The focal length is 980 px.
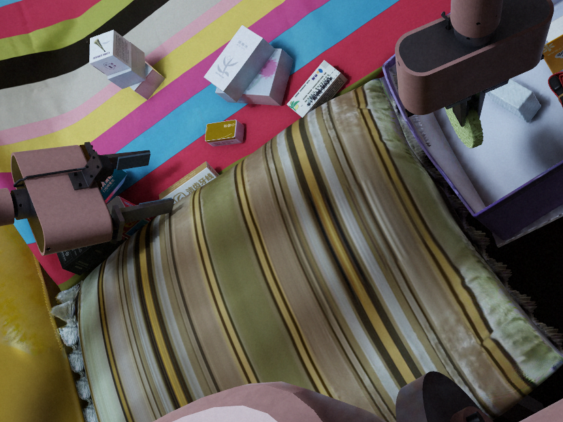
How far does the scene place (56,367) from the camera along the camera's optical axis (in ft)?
4.199

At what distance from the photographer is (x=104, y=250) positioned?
1.311m

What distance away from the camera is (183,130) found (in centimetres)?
133.2

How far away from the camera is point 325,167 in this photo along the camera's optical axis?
1.119 metres

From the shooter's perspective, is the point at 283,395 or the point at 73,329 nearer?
the point at 283,395

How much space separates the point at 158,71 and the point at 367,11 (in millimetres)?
319

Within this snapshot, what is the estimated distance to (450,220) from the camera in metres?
1.063

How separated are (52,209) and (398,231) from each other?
1.324 feet

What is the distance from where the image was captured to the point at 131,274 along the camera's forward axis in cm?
121.0

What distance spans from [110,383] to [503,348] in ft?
1.556

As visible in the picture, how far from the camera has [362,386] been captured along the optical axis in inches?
40.10

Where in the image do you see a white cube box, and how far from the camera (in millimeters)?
(135,74), 1328 millimeters

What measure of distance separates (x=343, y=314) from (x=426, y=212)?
14.3 cm

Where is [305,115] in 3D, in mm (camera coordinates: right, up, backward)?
(29, 118, -1216)

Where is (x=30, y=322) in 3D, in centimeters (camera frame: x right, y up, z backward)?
(-33.7, -15.0, -132.0)

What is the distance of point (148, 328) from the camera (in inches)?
45.20

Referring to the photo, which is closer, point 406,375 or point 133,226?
point 406,375
